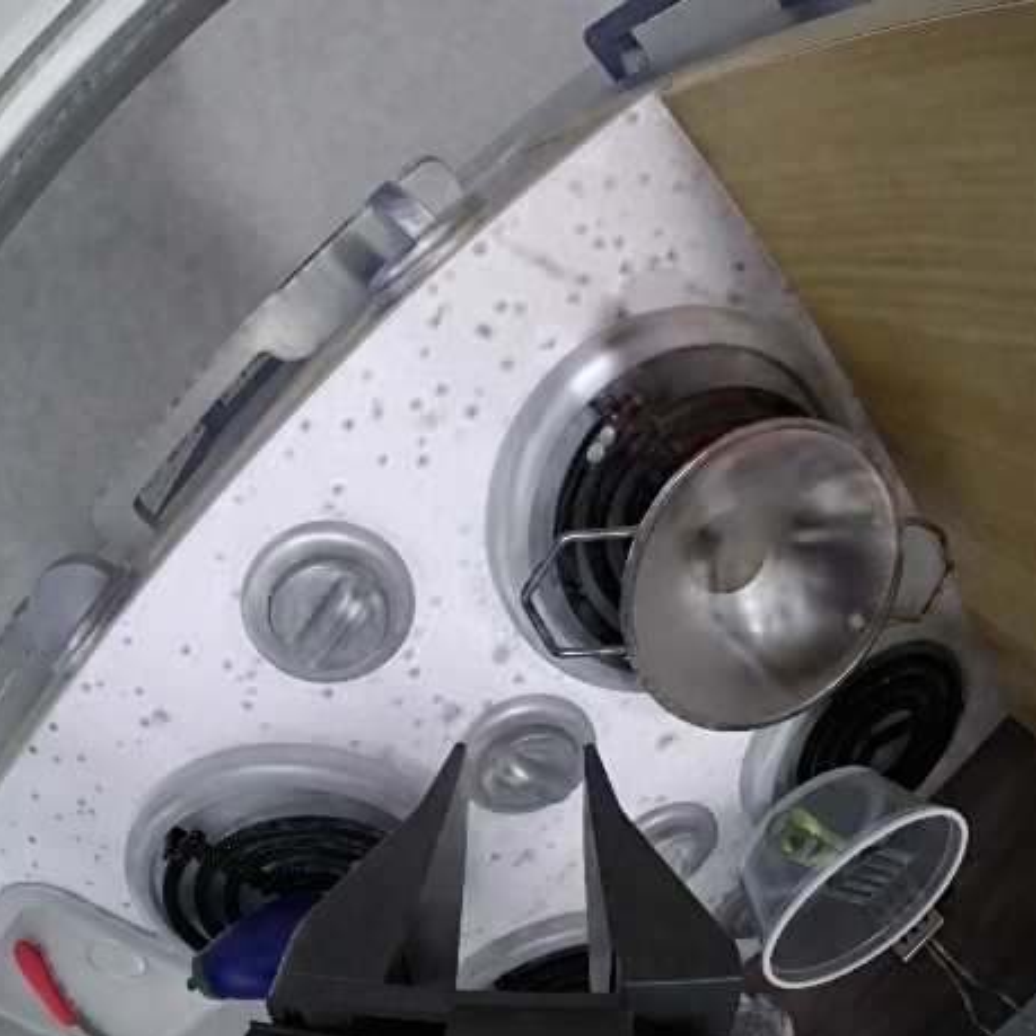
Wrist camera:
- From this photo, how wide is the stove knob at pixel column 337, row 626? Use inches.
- 1.4 in
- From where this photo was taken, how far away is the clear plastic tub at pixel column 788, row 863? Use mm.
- 264 mm
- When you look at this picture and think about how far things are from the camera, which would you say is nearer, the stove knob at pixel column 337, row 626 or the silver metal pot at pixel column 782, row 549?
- the stove knob
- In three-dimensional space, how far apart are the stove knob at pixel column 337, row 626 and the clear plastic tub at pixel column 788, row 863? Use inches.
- 7.7 in
